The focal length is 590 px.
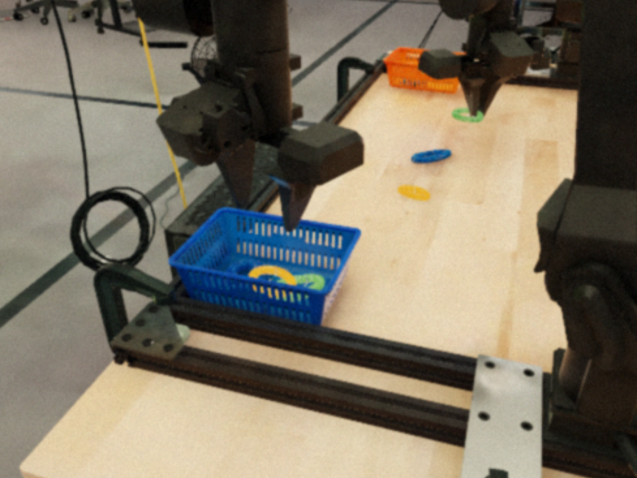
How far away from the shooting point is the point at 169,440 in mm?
442

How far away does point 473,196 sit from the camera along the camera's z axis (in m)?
0.769

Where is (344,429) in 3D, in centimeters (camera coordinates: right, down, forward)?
(2.0, 14.4, 44.9)

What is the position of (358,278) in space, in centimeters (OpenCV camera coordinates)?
(4.2, 4.1, 61.5)

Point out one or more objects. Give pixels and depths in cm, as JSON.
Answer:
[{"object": "blue basket", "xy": [252, 300], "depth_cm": 54.2}]

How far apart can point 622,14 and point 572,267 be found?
14.0 centimetres

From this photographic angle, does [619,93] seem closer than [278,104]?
Yes

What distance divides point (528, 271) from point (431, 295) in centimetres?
11.5

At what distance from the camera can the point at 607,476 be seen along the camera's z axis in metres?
0.402

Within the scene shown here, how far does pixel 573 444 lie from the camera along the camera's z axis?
40.6 cm

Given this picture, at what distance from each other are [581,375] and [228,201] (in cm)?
105.7

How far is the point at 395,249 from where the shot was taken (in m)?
0.661

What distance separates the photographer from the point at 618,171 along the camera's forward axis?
325mm

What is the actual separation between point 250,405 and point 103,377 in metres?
0.130

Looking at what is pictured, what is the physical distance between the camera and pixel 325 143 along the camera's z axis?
434 mm

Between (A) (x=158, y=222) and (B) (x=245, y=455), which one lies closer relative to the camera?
(B) (x=245, y=455)

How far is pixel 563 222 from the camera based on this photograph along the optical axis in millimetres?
344

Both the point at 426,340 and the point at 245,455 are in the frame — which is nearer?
the point at 245,455
